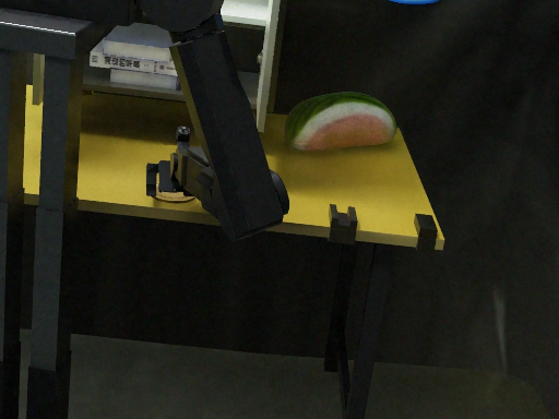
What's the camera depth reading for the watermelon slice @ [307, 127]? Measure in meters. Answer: 2.56 m.
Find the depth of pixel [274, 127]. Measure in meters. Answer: 2.78 m.
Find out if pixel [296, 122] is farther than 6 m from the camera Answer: Nope.
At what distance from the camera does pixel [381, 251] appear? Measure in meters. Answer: 2.28 m.
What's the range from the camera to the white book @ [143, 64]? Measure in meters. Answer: 2.49 m.
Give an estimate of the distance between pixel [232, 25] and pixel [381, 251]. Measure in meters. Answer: 0.80 m.
